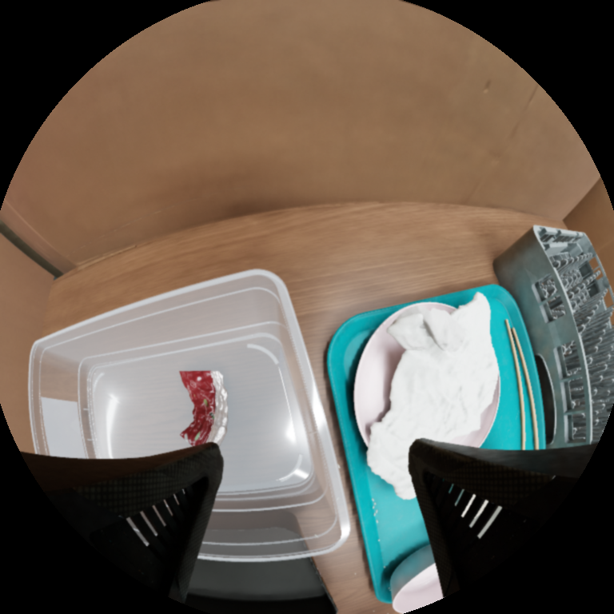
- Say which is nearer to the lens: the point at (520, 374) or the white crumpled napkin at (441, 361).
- the white crumpled napkin at (441, 361)
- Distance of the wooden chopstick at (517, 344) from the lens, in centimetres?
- 21.4 centimetres
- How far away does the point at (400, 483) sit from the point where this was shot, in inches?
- 5.4 inches
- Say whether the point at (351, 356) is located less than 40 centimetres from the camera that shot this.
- yes
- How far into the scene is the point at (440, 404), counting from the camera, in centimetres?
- 17.1 centimetres
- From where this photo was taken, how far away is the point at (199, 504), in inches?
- 1.7 inches
